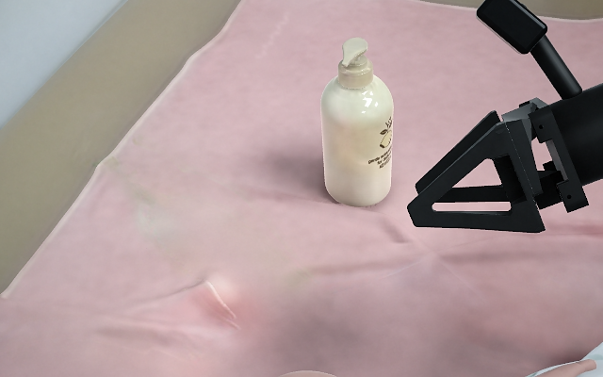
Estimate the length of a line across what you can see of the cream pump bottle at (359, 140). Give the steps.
Physical span ≈ 6.8 cm
Edges: (322, 140), (391, 140)
Span in the image = 391 − 322 = 69 px
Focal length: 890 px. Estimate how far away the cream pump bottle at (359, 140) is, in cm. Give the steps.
Distance = focal length × physical span ÷ span in the image = 890 × 6.8 ÷ 69 = 87.7 cm
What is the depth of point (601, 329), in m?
0.769
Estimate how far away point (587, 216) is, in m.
0.875
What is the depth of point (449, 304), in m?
0.798
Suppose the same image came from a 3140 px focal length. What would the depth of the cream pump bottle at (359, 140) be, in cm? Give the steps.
Distance = focal length × physical span ÷ span in the image = 3140 × 6.8 ÷ 69 = 309.4 cm
